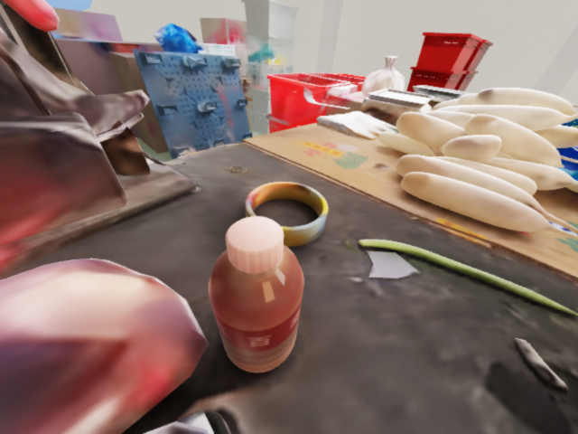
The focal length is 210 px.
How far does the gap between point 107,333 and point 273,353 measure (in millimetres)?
125

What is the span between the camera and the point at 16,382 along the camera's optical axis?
0.121m

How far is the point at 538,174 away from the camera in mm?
478

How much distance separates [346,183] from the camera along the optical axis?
50.4 cm

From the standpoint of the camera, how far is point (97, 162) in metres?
0.287

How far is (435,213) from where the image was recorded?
1.418 feet

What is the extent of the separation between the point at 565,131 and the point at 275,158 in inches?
29.20

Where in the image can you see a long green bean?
[495,278]

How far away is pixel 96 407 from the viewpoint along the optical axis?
0.131 meters

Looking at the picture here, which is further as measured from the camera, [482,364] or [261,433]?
[482,364]

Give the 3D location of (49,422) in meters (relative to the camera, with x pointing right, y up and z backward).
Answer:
(-0.136, -0.116, -0.119)

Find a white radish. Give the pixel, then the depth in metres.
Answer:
(523, 139), 0.490 metres

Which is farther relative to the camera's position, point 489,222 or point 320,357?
point 489,222

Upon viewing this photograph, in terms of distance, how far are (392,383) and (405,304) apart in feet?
0.321

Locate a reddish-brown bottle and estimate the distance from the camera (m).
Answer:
[256,304], 0.141 m

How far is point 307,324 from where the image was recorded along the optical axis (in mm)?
245

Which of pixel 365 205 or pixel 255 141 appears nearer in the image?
pixel 365 205

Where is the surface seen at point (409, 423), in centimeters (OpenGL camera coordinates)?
(10.6, -18.2, -18.5)

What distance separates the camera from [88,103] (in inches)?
12.06

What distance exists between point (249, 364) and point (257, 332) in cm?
6.2
